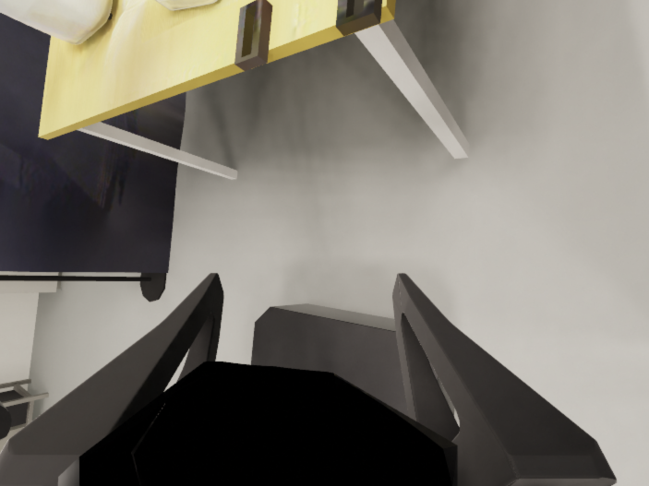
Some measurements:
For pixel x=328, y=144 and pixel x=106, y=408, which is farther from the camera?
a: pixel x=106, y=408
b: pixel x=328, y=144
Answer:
b
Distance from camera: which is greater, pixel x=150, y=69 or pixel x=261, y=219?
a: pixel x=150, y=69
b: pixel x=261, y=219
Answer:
b
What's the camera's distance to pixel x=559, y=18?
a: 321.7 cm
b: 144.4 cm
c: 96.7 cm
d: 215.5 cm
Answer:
c
